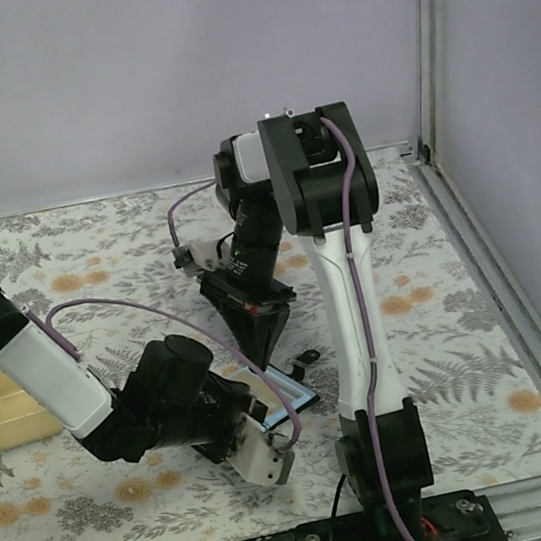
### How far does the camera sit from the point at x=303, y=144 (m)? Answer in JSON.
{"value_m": 1.81}

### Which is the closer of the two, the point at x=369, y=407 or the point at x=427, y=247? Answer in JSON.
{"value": "point at x=369, y=407"}

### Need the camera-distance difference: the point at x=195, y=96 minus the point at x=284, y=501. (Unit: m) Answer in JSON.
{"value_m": 0.50}

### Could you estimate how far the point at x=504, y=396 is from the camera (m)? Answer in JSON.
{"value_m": 2.06}

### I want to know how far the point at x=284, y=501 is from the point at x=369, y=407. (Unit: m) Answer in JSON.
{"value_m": 0.23}

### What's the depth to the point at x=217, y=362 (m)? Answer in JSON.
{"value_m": 2.14}

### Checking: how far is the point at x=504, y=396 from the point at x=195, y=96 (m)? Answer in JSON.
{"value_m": 0.66}

